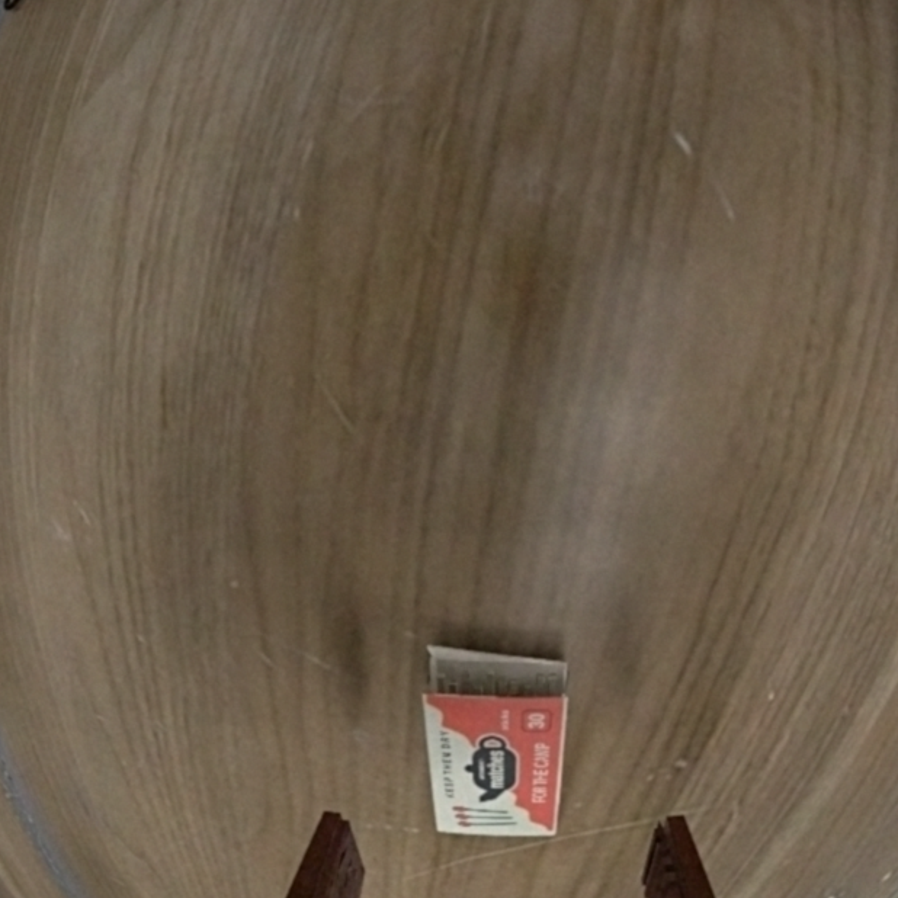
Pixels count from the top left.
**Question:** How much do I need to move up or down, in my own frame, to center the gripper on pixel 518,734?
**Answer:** Up by 1.0 centimeters

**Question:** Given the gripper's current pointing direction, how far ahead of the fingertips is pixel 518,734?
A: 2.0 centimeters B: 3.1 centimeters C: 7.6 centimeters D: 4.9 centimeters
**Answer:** B

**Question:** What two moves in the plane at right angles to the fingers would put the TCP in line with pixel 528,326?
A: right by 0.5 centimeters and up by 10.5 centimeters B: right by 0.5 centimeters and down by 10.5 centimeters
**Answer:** A

